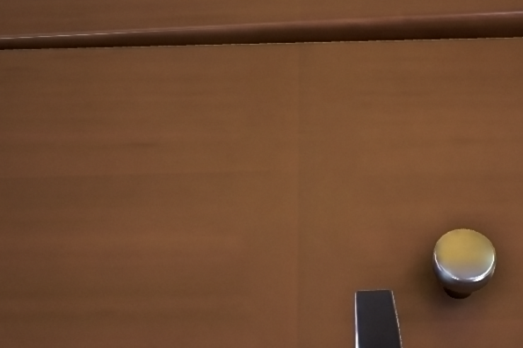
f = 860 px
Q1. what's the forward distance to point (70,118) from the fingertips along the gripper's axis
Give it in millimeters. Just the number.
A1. 93

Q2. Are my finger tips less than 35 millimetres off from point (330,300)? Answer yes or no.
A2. no

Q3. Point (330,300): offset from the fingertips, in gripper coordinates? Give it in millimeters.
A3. 34 left, 14 down, 45 forward

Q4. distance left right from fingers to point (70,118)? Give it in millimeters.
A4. 111 left

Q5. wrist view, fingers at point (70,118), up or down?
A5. up

